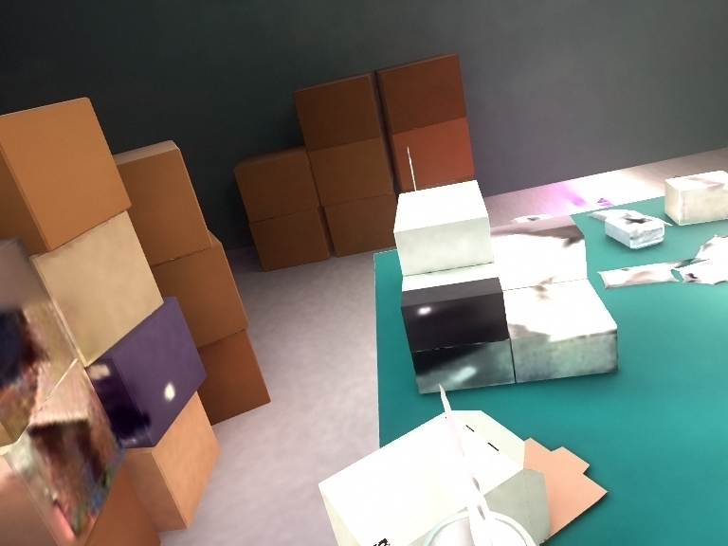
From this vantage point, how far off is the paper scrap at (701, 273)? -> 132.9 centimeters.
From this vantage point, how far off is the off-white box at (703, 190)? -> 156.2 centimeters.
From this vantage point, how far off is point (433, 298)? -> 106.8 centimeters.
